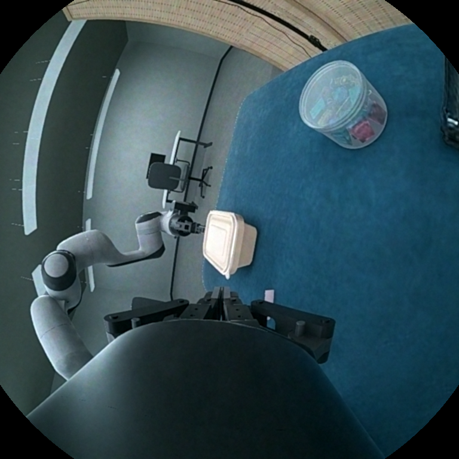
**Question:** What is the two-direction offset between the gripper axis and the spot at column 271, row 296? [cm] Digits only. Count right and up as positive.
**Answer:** [8.2, -5.1]

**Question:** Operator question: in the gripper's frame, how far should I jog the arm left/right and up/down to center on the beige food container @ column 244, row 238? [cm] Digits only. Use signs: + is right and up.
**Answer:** [3.7, 5.1]

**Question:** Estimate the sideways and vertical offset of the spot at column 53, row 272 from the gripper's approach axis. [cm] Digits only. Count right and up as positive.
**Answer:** [-40.0, -3.3]

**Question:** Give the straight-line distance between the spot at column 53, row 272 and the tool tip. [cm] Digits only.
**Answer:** 42.4

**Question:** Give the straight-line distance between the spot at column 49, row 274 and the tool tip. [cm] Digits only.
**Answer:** 43.1

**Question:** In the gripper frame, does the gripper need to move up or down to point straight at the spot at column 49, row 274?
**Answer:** down

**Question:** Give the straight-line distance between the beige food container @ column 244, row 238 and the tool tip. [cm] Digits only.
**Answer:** 22.6

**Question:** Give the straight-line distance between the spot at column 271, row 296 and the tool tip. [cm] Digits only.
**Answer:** 18.7

